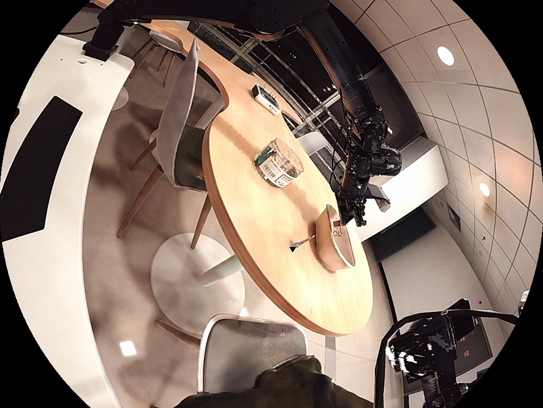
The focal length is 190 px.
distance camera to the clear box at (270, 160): 0.376 m.
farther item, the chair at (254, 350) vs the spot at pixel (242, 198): The chair at (254, 350).
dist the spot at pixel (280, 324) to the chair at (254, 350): 0.168 m.
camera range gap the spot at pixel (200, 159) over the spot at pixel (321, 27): 0.566 m.
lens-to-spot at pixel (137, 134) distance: 1.075 m.
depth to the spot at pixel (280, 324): 0.575 m.
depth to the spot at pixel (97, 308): 0.438 m.
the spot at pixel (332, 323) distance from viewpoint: 0.288 m.
